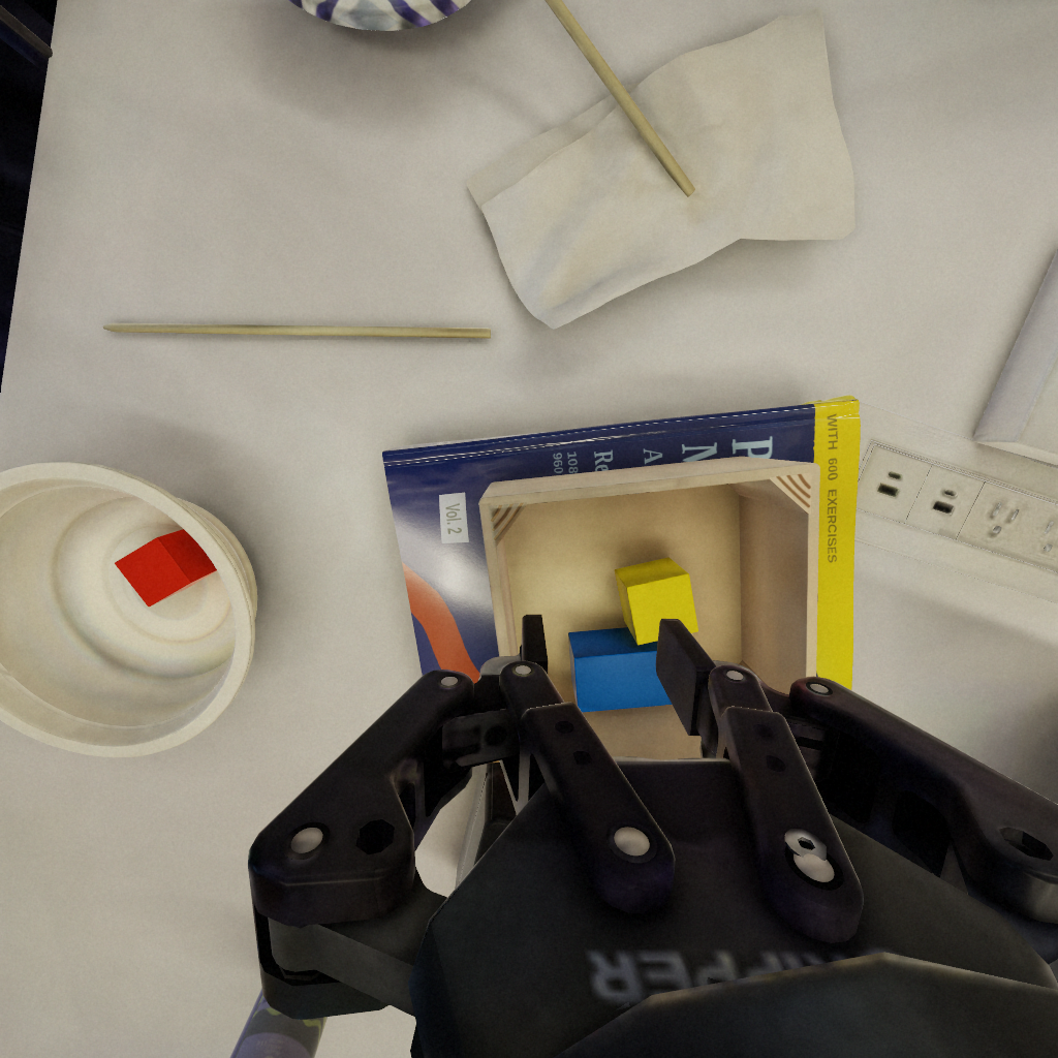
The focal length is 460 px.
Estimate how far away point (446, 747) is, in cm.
11.1
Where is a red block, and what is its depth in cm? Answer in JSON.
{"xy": [167, 571], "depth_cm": 24.9}
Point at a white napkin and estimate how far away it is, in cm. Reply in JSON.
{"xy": [593, 208], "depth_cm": 24.1}
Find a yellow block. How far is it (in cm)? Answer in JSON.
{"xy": [643, 589], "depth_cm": 21.5}
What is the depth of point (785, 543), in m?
0.199
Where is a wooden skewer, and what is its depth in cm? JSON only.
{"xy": [426, 333], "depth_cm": 25.7}
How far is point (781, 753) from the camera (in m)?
0.085
